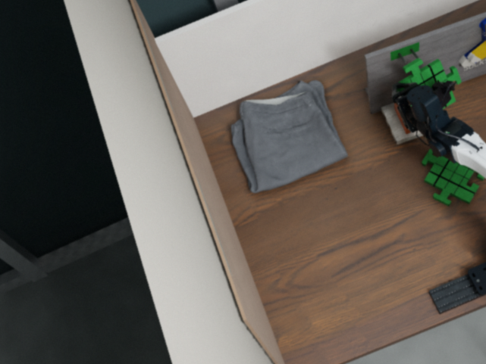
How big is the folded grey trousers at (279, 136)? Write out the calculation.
Real size ≈ 28.3 cm
Edges: (236, 152), (332, 118)
Apparent size = sqrt((332 - 236)^2 + (152 - 118)^2) = 102 px
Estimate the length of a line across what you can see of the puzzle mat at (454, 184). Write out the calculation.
Real size ≈ 13.0 cm
Edges: (429, 172), (474, 194)
Apparent size = sqrt((474 - 429)^2 + (194 - 172)^2) = 50 px
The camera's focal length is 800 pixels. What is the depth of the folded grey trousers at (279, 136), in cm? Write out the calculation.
Depth = focal length * real size / apparent size = 800 * 28.3 / 102 = 222.0 cm
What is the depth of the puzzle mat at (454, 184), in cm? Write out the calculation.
Depth = focal length * real size / apparent size = 800 * 13.0 / 50 = 208.0 cm
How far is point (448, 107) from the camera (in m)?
2.199
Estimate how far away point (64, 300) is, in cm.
293.4
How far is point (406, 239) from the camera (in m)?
2.048
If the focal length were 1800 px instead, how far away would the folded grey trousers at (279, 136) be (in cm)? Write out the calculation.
Depth = focal length * real size / apparent size = 1800 * 28.3 / 102 = 499.4 cm
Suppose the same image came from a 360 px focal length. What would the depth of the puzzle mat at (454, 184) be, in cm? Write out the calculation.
Depth = focal length * real size / apparent size = 360 * 13.0 / 50 = 93.6 cm
